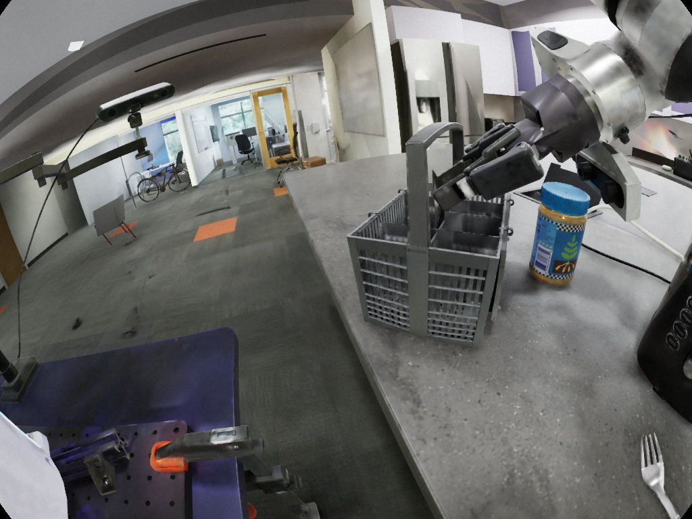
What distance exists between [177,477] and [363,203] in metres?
0.681

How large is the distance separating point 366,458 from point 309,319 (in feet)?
3.302

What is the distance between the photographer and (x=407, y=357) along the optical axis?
0.948 ft

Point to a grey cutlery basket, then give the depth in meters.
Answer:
(424,254), 0.254 meters

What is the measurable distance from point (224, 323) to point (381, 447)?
53.76 inches

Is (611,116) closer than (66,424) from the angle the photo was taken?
Yes

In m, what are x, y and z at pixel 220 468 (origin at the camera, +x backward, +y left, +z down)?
(-0.188, 0.107, 0.178)

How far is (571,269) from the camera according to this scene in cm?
32.3

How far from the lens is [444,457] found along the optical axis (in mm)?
185

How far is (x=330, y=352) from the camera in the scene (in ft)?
5.163

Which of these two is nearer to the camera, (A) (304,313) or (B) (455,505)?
(B) (455,505)

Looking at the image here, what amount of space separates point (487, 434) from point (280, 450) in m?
1.178

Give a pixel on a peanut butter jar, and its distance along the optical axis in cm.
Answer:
(551, 228), 31.3 cm

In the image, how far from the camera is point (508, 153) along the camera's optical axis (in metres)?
0.191

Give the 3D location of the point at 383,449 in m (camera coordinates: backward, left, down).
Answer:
(-1.028, -0.155, 0.786)

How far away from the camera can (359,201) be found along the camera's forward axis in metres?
0.754

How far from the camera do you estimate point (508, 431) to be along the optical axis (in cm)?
19.1

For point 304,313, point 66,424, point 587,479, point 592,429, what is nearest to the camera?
point 587,479

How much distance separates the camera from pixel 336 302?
16.45 inches
